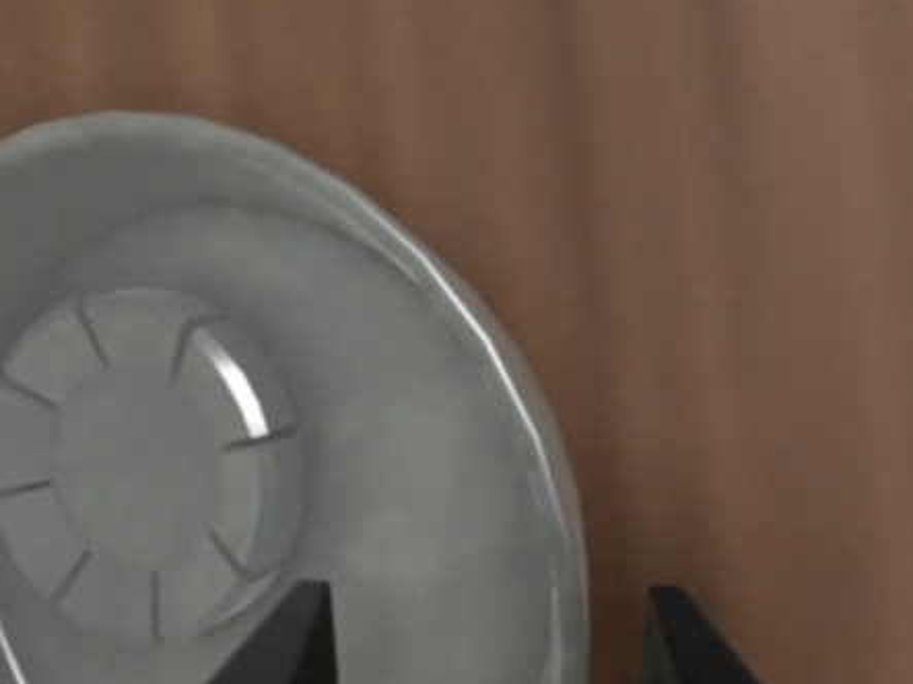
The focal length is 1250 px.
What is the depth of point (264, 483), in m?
0.135
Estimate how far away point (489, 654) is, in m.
0.134
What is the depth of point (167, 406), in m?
0.142
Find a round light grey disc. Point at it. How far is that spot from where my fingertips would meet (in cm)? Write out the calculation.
Where the fingertips would meet: pixel (487, 635), depth ≈ 10.9 cm
Round light grey disc: pixel (153, 396), depth ≈ 14.3 cm
Ahead = object depth − fingertip depth = 14.3 − 10.9 = 3.4 cm
Right of the fingertips ≈ -3.7 cm
Down from the fingertips ≈ -1.8 cm
Total distance = √(ahead² + right² + down²) = √(3.4² + (-3.7)² + (-1.8)²) = 5.3 cm
